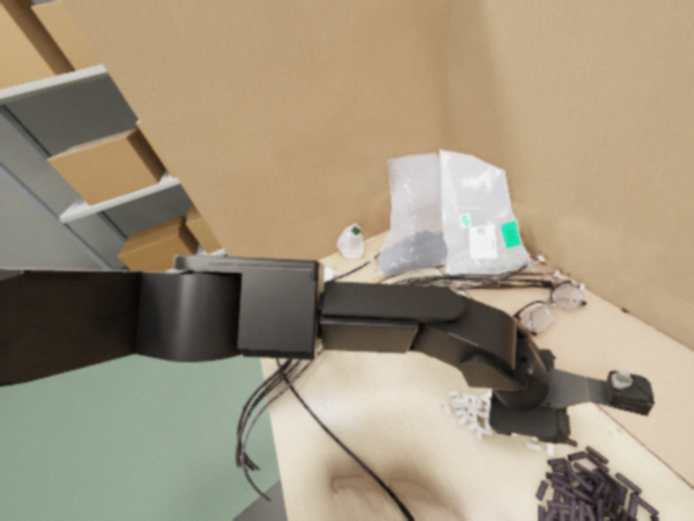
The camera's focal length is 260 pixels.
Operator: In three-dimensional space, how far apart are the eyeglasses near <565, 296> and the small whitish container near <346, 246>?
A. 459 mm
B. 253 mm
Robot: A. 459 mm
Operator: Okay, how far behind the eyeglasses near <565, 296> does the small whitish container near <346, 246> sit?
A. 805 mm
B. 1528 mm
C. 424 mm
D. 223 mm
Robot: D. 223 mm
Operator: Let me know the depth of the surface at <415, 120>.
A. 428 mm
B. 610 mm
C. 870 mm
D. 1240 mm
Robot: B. 610 mm
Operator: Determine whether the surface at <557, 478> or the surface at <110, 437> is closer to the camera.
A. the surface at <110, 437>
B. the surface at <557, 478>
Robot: B. the surface at <557, 478>
